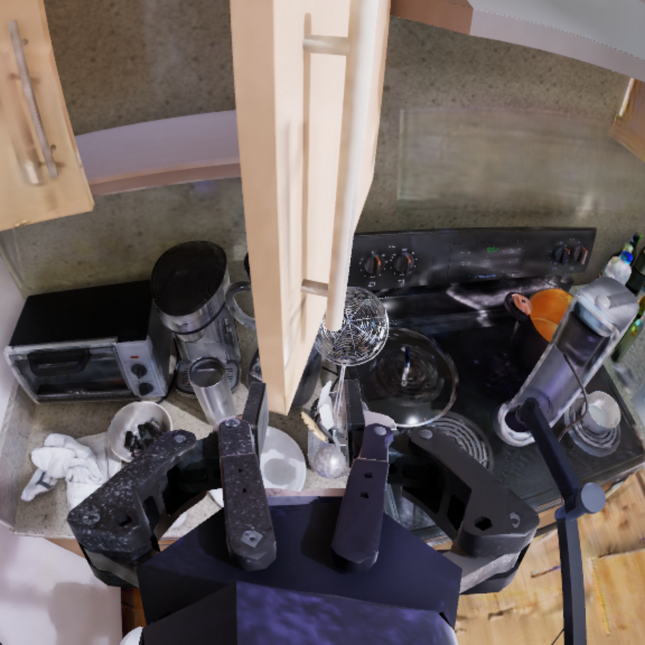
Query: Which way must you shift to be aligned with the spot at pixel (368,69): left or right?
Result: Right, no doubt.
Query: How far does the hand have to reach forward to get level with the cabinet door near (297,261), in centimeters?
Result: About 7.3 cm.
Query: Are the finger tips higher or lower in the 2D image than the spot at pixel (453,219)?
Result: The finger tips are lower in the 2D image.
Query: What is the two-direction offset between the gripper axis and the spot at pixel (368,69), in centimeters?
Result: It's 2.8 cm right and 15.0 cm up.
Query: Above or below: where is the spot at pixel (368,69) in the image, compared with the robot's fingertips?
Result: The spot at pixel (368,69) appears above the robot's fingertips in the image.
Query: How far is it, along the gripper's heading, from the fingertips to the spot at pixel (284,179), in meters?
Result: 0.025 m from the fingertips.
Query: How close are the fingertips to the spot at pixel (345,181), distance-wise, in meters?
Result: It's 0.110 m.
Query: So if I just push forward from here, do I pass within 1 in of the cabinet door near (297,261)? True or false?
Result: False
